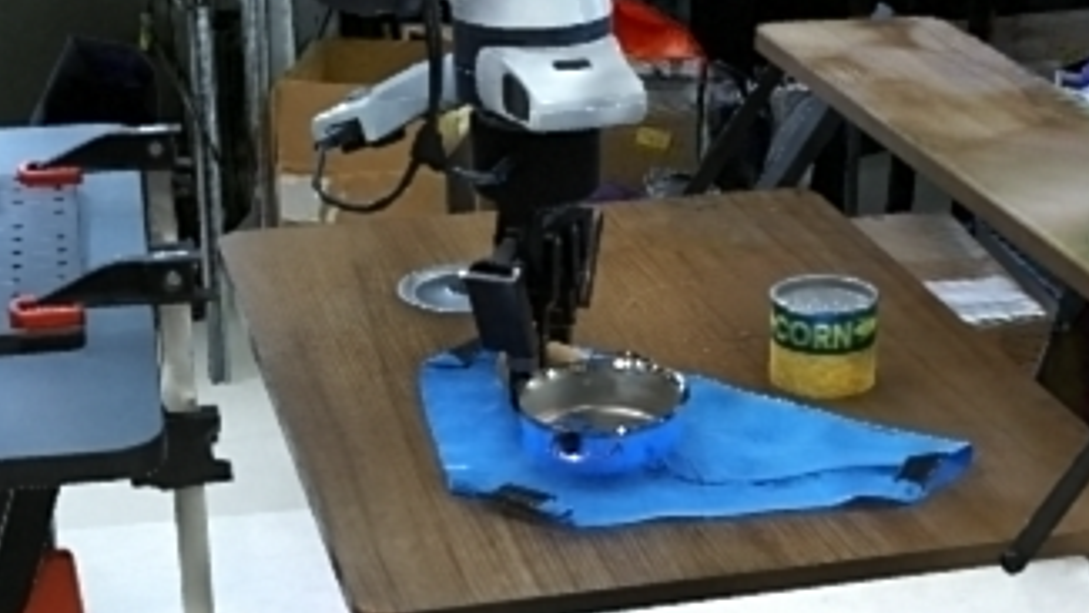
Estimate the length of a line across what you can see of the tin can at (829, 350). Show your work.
Actual span ≈ 6.1 cm
Edges: (770, 347), (873, 353)
Apparent span = √((873 - 770)² + (353 - 347)²) = 103 px
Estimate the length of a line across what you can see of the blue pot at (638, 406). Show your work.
Actual span ≈ 9.7 cm
Edges: (523, 436), (690, 389)
Apparent span = √((690 - 523)² + (436 - 389)²) = 173 px
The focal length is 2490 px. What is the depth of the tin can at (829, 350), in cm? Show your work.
Depth = focal length × actual span / apparent span = 2490 × 6.1 / 103 = 147.5 cm
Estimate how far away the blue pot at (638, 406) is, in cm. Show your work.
Depth = focal length × actual span / apparent span = 2490 × 9.7 / 173 = 139.6 cm
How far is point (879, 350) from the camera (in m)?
1.556
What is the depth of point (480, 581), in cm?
124.4
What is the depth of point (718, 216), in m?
1.811
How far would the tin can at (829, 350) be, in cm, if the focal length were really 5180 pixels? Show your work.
Depth = focal length × actual span / apparent span = 5180 × 6.1 / 103 = 306.8 cm
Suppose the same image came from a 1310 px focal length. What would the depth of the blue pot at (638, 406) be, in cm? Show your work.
Depth = focal length × actual span / apparent span = 1310 × 9.7 / 173 = 73.5 cm
